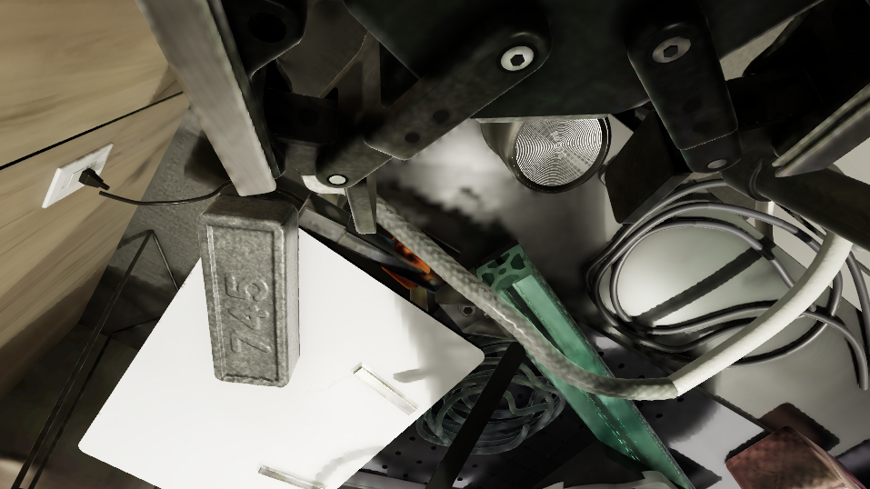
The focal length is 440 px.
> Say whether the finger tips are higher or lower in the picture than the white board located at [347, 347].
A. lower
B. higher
B.
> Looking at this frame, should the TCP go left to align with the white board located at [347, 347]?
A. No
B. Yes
B.
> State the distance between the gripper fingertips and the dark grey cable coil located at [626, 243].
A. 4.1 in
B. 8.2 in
B.
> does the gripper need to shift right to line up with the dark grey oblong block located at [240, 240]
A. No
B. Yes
A.
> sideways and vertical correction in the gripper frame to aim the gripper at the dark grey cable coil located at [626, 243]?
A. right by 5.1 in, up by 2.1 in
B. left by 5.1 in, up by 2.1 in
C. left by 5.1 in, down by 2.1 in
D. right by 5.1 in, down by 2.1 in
A.
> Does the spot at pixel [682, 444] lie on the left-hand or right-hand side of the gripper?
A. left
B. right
B.
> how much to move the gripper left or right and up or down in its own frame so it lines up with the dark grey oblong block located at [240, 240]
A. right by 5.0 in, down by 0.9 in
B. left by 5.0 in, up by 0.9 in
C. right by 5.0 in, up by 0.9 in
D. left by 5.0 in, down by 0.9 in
B.
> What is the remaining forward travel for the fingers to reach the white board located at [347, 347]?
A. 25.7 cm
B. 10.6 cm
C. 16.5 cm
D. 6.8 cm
C.
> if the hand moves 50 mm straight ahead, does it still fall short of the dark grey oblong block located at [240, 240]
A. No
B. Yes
B.
